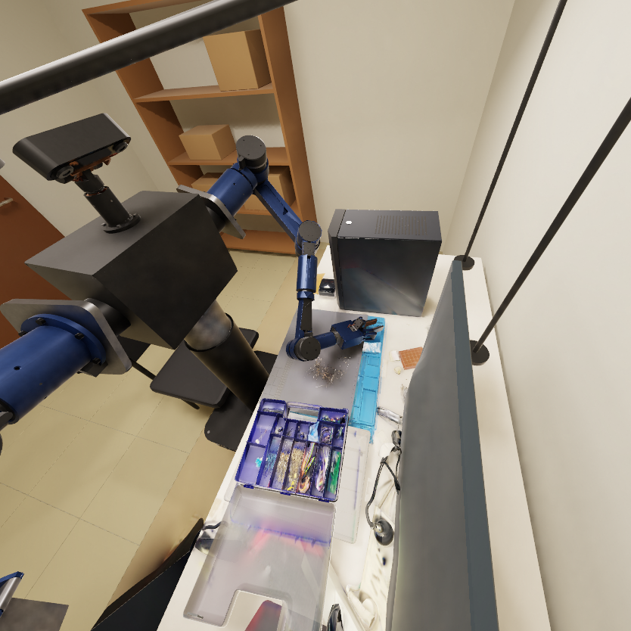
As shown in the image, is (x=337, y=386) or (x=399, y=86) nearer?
(x=337, y=386)

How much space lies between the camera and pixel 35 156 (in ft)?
1.22

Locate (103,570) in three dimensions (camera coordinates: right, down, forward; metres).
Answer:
(-0.966, 1.167, 1.357)

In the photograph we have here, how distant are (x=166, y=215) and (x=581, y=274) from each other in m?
0.92

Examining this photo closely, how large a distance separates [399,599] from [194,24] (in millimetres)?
738

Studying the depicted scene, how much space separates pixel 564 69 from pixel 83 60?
114.7cm

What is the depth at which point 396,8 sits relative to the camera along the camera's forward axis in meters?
1.23

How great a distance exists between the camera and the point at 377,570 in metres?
0.56

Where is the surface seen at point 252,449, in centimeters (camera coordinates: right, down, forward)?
(-15.2, 33.6, 69.5)

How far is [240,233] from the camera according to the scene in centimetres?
75.1

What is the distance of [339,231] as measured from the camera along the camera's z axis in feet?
2.54

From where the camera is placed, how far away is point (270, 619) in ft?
1.89

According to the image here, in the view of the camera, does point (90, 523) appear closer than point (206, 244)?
No

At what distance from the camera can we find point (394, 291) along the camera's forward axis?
87.8 centimetres

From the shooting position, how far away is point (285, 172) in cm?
203.2

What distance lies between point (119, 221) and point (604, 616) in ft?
3.63

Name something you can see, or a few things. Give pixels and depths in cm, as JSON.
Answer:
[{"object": "black computer case", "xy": [393, 257], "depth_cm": 76.2}, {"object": "translucent plastic container", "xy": [259, 524], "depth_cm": 62.2}]
